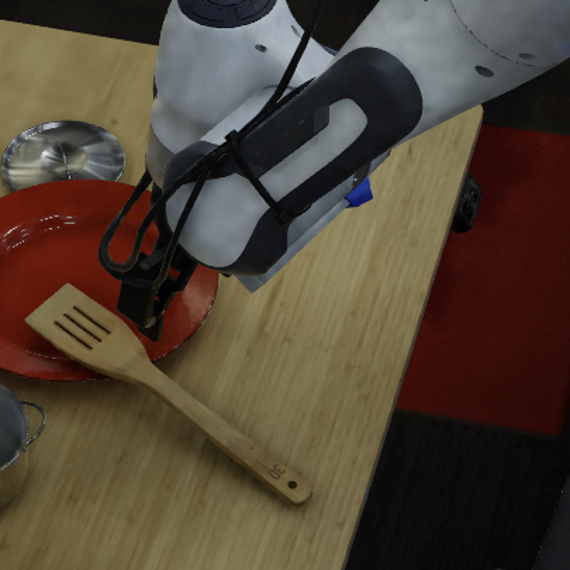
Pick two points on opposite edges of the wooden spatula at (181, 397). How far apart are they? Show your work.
Actual size ≈ 29.6 cm
Opposite edges: (43, 302), (313, 488)
Apparent size = sqrt((313 - 43)^2 + (488 - 302)^2) = 328 px
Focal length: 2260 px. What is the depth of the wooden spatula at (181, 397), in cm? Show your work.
Distance from the camera = focal length * actual size / apparent size = 2260 * 29.6 / 328 = 204.0 cm
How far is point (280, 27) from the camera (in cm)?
154.9
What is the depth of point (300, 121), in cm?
142.0
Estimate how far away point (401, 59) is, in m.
1.366
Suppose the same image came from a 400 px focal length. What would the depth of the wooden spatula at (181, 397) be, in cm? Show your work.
Distance from the camera = focal length * actual size / apparent size = 400 * 29.6 / 328 = 36.1 cm
